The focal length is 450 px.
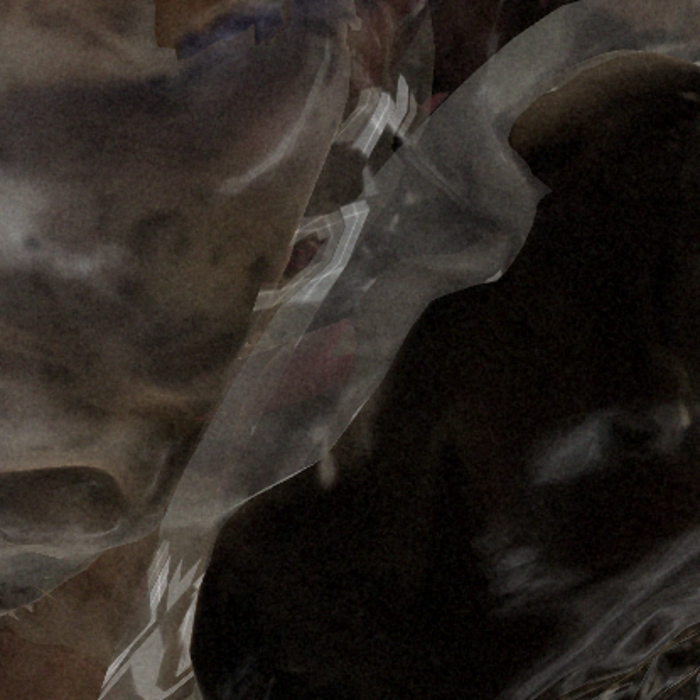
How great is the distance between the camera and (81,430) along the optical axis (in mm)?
80

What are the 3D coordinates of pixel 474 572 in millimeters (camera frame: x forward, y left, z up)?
(55, -17, -31)

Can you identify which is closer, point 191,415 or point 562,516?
point 562,516

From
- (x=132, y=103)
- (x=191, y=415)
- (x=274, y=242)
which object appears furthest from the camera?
(x=191, y=415)

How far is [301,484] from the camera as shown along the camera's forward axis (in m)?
0.07

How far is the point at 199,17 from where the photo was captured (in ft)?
0.18

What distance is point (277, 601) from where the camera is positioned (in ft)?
0.24

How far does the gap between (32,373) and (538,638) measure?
0.09 meters

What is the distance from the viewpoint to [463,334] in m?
0.06

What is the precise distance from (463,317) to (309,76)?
1.74 inches

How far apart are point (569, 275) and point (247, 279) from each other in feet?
0.18

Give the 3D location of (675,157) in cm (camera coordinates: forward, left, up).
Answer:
(6.1, -5.6, 3.8)

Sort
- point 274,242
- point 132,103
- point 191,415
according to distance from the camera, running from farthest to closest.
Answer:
point 191,415
point 274,242
point 132,103

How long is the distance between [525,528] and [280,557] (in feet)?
0.13

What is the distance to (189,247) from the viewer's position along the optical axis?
0.06m

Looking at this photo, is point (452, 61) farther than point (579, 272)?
Yes

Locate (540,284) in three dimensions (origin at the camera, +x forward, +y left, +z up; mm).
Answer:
(67, -30, 11)

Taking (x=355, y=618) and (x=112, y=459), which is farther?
(x=112, y=459)

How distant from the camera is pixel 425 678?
2.26 inches

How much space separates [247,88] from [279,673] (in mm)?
112

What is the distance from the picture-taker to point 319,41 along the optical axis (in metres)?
0.06

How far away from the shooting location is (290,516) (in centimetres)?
6.9

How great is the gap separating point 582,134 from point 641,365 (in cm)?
5.2
